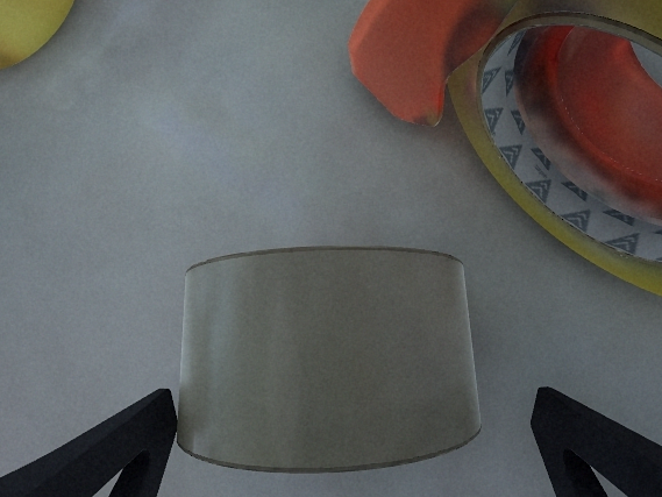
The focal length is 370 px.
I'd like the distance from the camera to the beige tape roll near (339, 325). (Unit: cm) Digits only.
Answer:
7.8
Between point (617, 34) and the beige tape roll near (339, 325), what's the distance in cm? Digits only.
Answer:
7.8
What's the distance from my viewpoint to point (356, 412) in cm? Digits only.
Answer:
7.5
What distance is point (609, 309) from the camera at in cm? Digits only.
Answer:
14.0
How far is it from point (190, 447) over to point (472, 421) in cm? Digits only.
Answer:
6.7
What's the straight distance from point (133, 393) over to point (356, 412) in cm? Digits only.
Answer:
15.1
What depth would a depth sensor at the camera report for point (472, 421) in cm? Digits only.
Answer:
9.0
